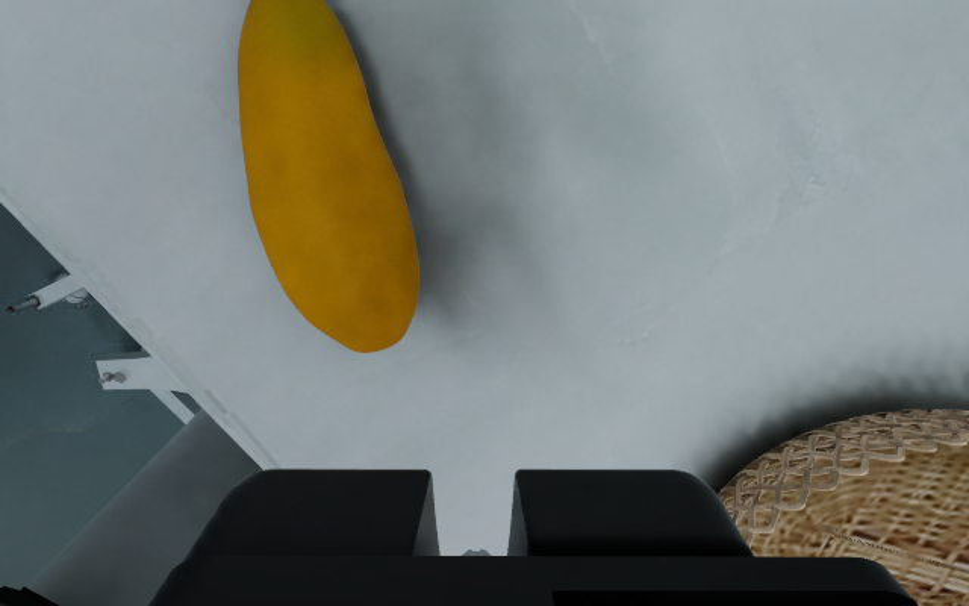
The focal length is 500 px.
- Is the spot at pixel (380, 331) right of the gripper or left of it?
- Left
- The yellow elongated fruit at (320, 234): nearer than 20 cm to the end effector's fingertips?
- Yes
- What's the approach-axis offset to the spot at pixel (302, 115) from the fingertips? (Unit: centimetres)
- About 7.3 cm
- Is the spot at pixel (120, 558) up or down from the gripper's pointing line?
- Down
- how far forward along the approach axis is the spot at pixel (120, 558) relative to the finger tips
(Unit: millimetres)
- About 179 mm
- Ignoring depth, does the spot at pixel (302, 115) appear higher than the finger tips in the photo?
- Yes
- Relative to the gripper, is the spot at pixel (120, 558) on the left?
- Yes
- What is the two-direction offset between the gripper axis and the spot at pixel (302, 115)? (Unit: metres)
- 0.059 m to the left, then 0.124 m up
